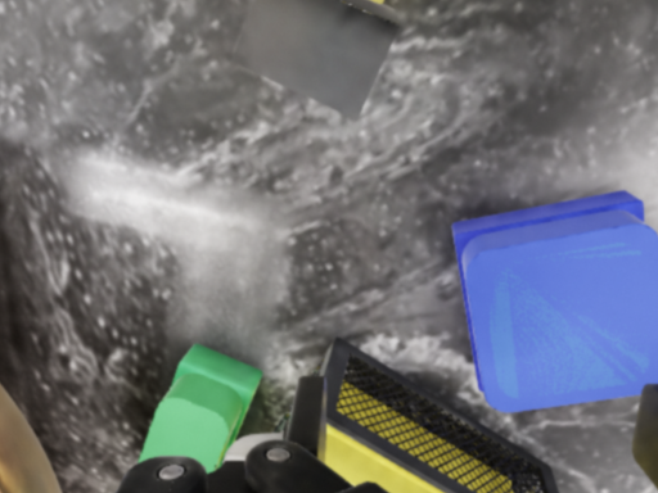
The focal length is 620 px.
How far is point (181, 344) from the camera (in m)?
0.26
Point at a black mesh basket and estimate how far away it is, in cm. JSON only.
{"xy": [364, 437], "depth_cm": 20.2}
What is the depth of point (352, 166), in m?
0.23
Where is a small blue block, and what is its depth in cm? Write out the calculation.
Pixel: (578, 313)
Endpoints: (551, 204), (583, 402)
Span in the image = sqrt((583 - 551)^2 + (402 - 204)^2) = 201 px
True span: about 7.0 cm
Depth = focal length * true span / span in the image = 620 * 7.0 / 201 = 21.6 cm
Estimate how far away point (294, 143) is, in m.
0.23
